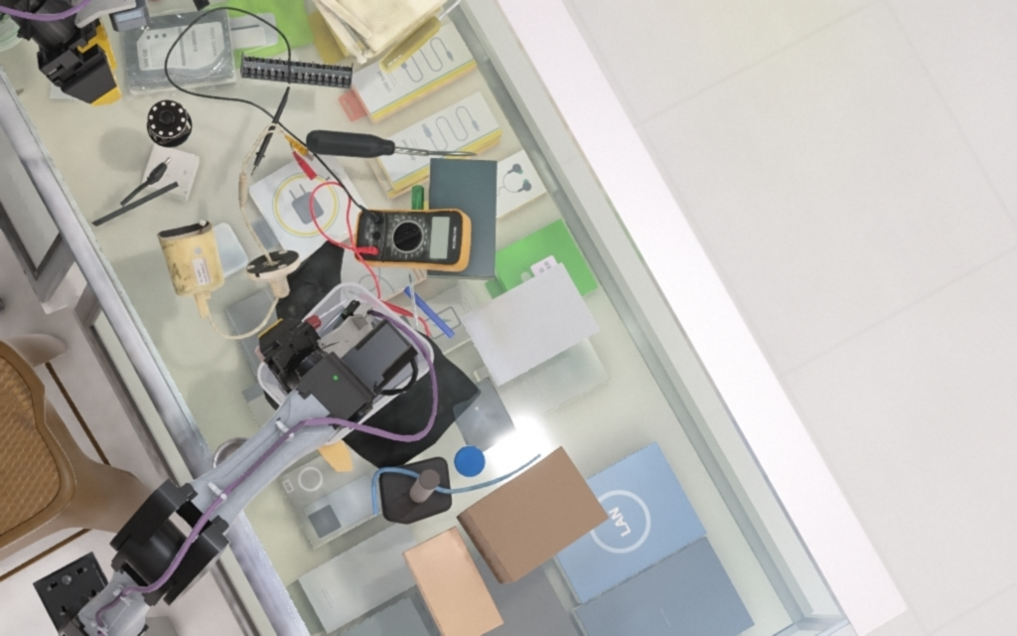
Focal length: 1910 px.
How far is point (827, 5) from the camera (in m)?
3.371
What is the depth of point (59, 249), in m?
2.461
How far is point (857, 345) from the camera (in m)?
3.284
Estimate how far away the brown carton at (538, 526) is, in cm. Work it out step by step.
Physical size ~ 9.9 cm
Opposite edges: (508, 481), (556, 553)
Apparent size = sqrt((556 - 508)**2 + (553 - 481)**2) = 87 px
Distance = focal length * physical size / apparent size = 1910 * 9.9 / 87 = 217.3 cm
